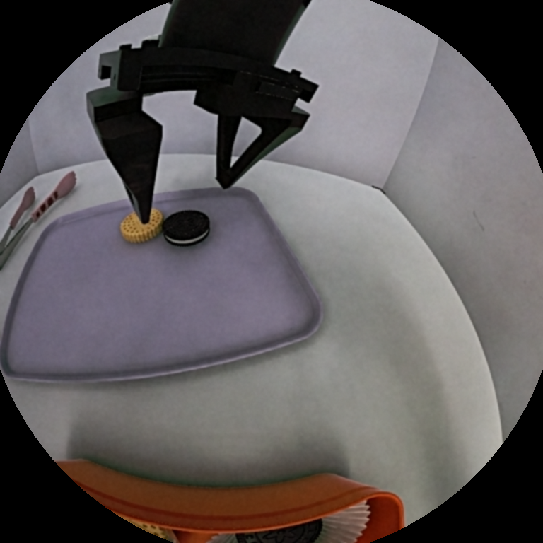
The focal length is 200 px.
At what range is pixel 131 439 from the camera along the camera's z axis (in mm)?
67

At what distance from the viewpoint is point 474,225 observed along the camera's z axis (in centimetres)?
22.0

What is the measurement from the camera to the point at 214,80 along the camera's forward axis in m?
0.046

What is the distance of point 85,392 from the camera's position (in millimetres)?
74

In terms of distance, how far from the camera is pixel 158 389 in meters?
0.095

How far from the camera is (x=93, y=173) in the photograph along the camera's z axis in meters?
0.267

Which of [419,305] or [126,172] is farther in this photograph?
[419,305]

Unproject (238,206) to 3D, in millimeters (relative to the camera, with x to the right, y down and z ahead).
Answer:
(-41, -82, 238)

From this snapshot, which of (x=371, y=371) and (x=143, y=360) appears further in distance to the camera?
(x=371, y=371)

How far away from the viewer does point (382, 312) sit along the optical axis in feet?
0.566

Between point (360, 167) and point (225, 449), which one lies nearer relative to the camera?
point (225, 449)

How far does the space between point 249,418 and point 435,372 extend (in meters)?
0.183

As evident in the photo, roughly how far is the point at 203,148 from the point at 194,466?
528 millimetres

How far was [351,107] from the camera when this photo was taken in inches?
12.75

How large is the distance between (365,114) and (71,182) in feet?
2.097

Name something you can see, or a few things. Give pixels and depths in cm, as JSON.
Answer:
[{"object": "purple tray", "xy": [141, 304], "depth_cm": 12.8}]

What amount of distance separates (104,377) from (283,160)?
0.505 meters

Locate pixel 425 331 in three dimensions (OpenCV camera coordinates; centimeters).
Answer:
(16.9, 6.6, 16.6)
